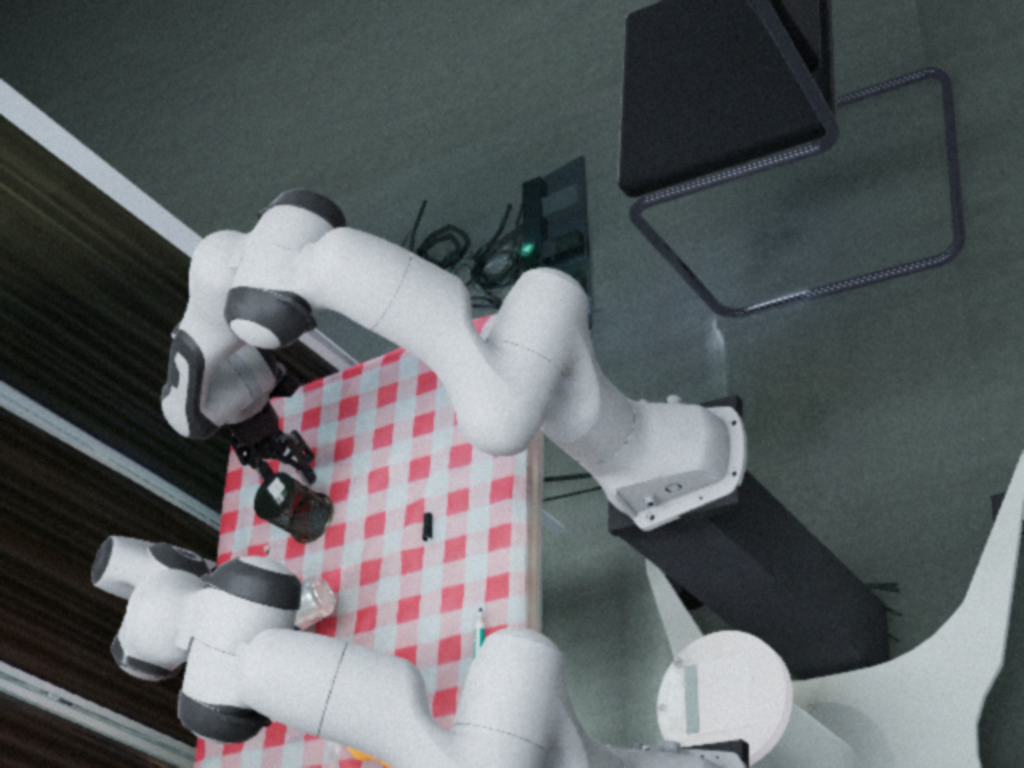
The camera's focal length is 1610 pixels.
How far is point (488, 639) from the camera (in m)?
1.820
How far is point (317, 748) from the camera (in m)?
2.405
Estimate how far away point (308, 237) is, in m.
2.019
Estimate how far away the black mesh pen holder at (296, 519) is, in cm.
262.9
